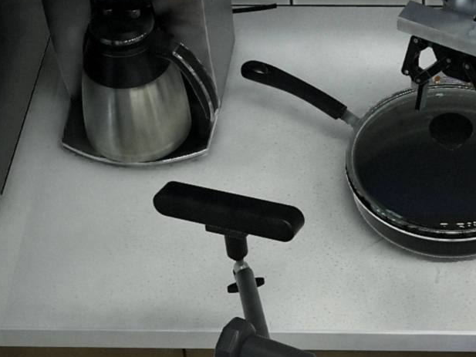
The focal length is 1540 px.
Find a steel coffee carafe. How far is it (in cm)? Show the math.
Position in the image: (145, 82)
Opposite edges: (82, 98), (212, 79)
Size in pixels = sqrt((212 - 82)**2 + (98 - 79)**2) = 131 px
True size ~ 18.2 cm
Distance = focal length * true size / size in pixels = 1540 * 18.2 / 131 = 214.0 cm
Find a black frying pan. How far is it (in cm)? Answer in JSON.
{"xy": [428, 245], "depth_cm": 198.2}
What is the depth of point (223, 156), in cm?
214.7
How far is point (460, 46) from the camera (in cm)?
182.7
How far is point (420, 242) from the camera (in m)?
1.982
